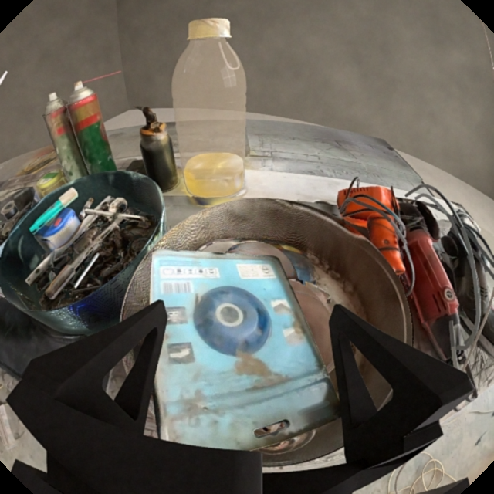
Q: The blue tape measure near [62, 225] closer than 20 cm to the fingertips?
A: No.
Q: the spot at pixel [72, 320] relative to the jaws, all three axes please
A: 19.7 cm to the left; 7.9 cm down; 4.1 cm forward.
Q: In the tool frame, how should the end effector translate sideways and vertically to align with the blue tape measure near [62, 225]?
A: 31.1 cm to the left; 1.8 cm down.
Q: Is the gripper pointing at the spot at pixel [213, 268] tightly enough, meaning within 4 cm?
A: No.
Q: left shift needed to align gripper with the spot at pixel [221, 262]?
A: Yes.
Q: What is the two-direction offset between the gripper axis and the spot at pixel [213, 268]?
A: 4.0 cm to the left; 5.0 cm down.
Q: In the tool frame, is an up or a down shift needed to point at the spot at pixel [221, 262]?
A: Down.
